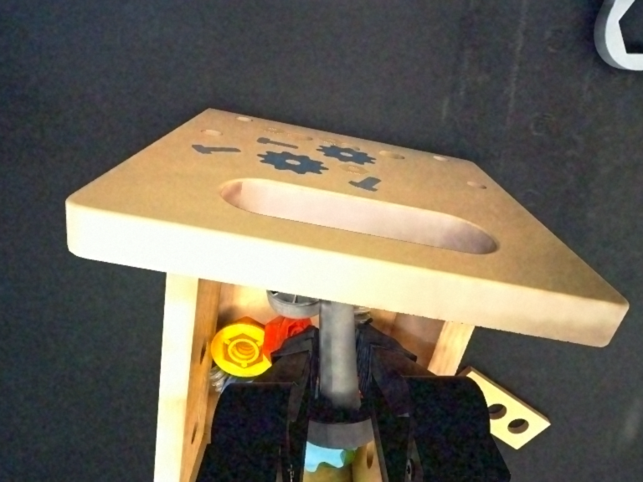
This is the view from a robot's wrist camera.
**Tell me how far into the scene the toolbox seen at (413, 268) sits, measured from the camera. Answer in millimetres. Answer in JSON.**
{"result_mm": 97}

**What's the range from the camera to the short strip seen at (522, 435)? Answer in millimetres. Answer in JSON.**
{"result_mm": 285}

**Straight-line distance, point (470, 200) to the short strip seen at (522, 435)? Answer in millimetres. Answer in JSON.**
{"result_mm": 206}

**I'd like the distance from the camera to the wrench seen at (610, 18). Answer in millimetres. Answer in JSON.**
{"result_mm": 182}

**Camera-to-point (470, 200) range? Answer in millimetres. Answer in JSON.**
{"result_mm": 153}

